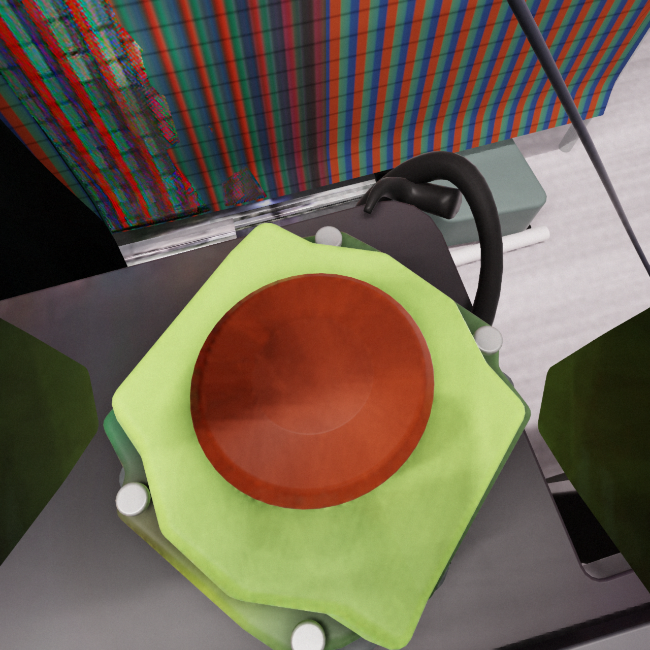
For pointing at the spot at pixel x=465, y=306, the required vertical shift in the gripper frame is down.
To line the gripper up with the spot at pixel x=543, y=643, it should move 6.3 cm right and 9.7 cm down.
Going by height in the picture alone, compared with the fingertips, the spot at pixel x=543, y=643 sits lower.
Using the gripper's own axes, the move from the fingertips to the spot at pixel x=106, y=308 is 7.5 cm left, 2.4 cm down and 10.0 cm forward.
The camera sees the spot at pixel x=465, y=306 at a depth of 19.1 cm.
